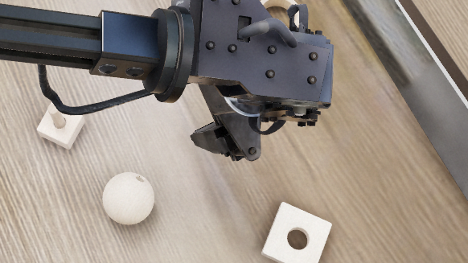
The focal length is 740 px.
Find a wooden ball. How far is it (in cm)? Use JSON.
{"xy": [137, 203], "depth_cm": 56.6}
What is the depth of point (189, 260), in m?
0.585
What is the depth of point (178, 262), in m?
0.585
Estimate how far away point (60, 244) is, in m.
0.594
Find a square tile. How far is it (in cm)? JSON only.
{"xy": [313, 250], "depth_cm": 57.6}
